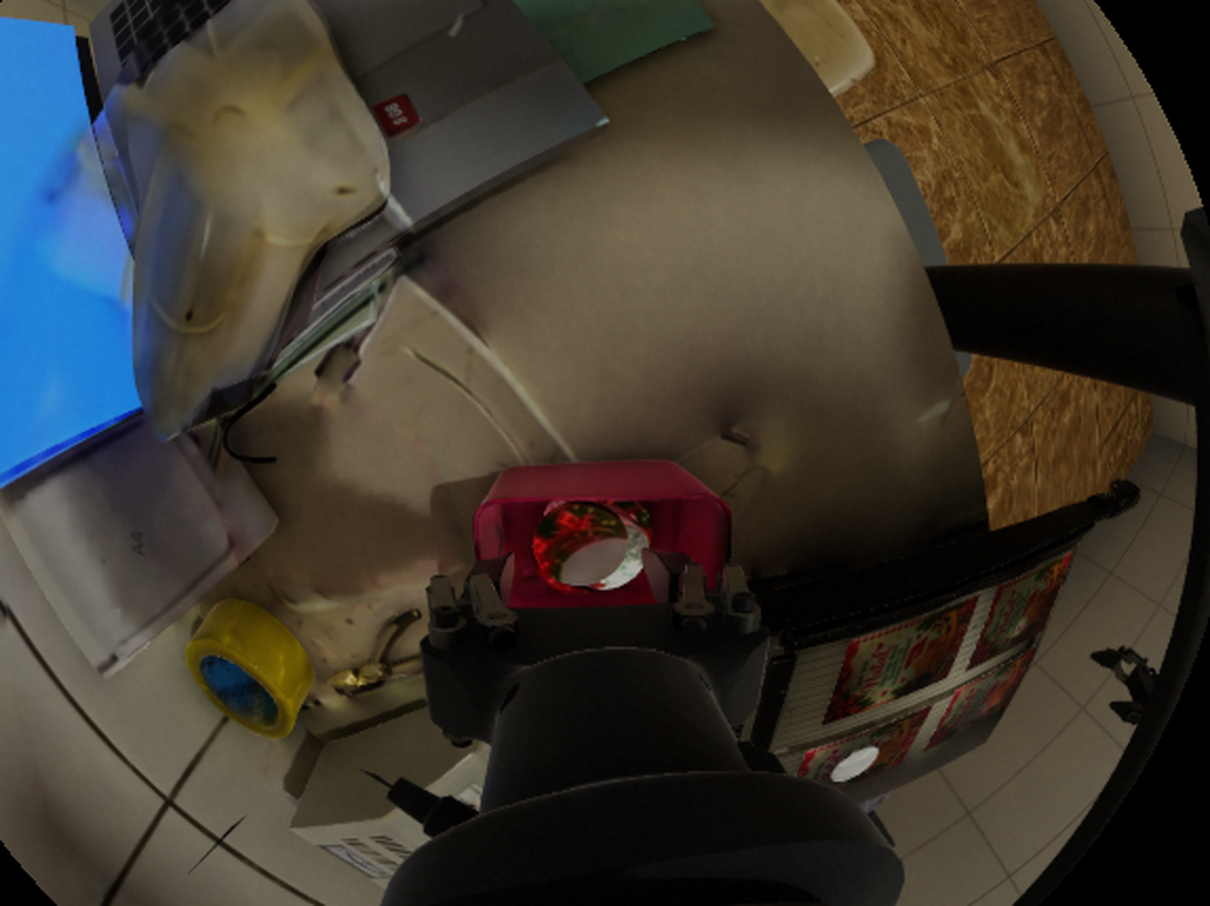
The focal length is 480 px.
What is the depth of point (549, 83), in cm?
18.8
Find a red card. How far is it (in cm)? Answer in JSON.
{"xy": [875, 654], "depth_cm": 27.0}
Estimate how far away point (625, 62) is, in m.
0.22
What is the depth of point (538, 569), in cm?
26.4
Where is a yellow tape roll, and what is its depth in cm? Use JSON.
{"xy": [254, 652], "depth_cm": 26.9}
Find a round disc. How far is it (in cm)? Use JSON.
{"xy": [572, 536], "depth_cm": 25.5}
